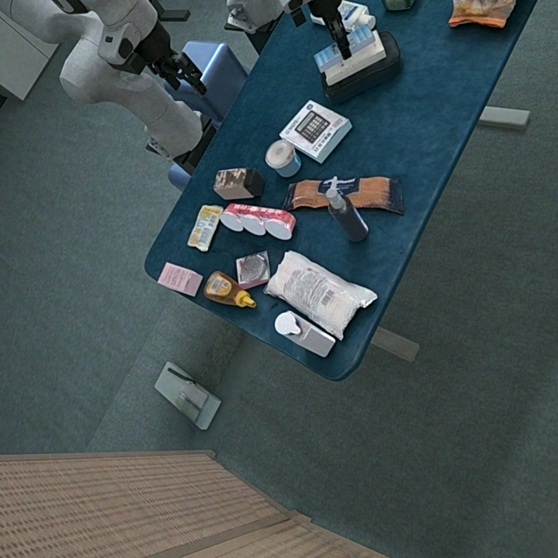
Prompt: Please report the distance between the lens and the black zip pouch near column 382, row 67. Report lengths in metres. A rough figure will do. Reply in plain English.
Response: It's about 1.00 m away.

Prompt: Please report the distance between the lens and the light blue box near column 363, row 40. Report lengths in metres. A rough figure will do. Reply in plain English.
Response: It's about 0.98 m away.

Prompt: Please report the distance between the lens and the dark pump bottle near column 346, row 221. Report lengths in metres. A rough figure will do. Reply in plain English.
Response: It's about 0.83 m away.

